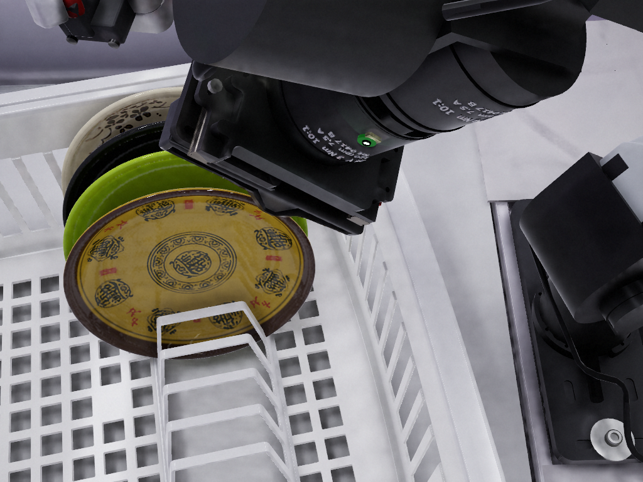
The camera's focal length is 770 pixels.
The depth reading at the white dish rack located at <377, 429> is 0.497 m.
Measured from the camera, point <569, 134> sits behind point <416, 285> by 0.229 m.
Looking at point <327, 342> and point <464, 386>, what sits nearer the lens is point <464, 386>.
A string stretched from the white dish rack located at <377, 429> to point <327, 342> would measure 0.070 m.
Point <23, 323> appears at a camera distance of 0.546 m.
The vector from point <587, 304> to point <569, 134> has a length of 0.249 m.
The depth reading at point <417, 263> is 0.407 m.
